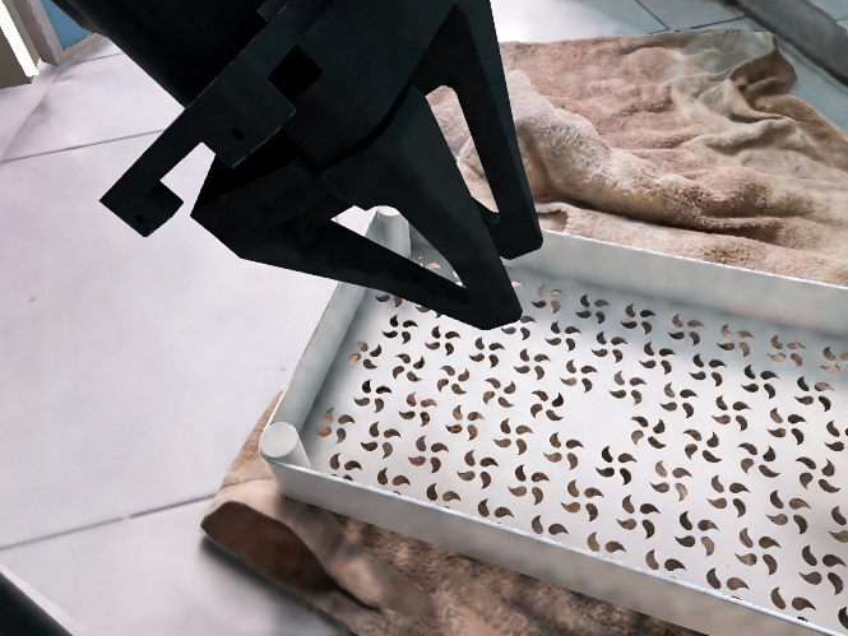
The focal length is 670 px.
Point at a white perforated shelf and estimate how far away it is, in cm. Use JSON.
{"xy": [708, 283], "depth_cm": 39.6}
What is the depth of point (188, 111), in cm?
12.2
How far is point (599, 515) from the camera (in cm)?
34.1
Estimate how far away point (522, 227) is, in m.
0.20
